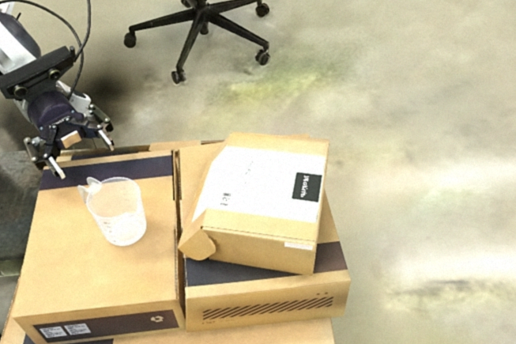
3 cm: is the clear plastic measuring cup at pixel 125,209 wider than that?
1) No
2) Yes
2) Yes
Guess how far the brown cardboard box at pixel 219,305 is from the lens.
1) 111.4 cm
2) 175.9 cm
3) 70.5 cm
3) 70.5 cm
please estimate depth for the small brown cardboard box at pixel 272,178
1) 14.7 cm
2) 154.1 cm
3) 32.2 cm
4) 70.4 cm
4) 70.4 cm
